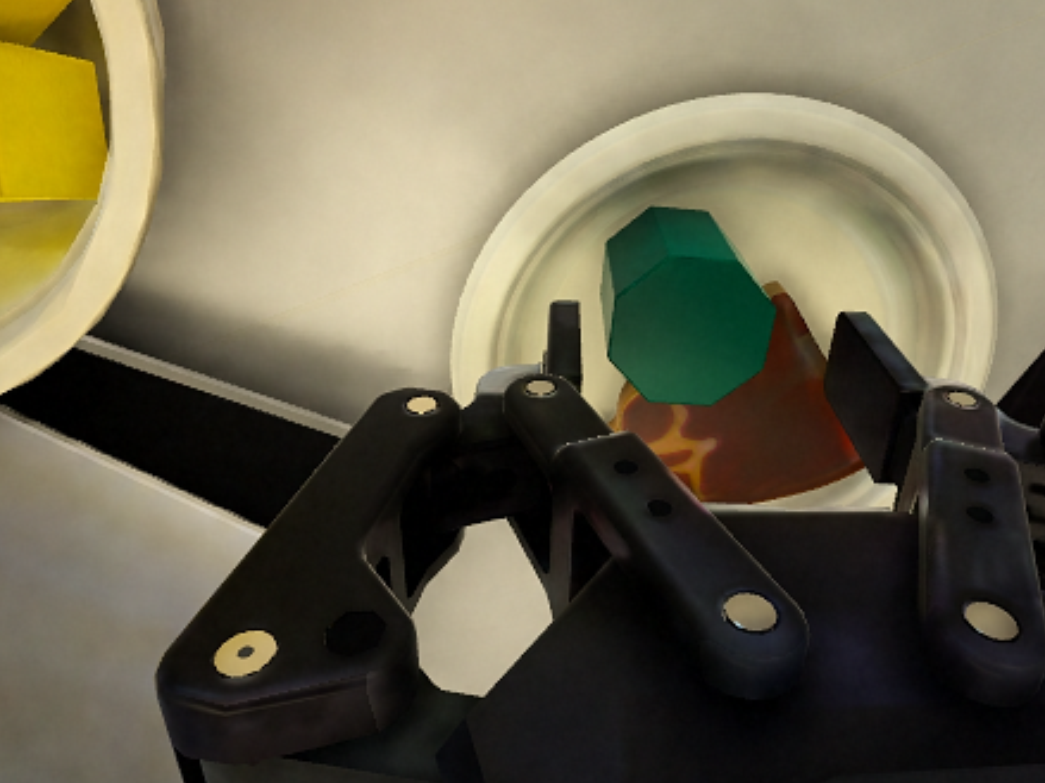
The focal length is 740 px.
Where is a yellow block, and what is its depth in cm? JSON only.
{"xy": [60, 146], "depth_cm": 15.5}
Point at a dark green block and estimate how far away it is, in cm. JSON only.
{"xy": [691, 317], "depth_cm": 16.9}
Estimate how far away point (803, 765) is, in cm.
6.7
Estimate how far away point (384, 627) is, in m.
0.08
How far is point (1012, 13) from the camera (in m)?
0.19
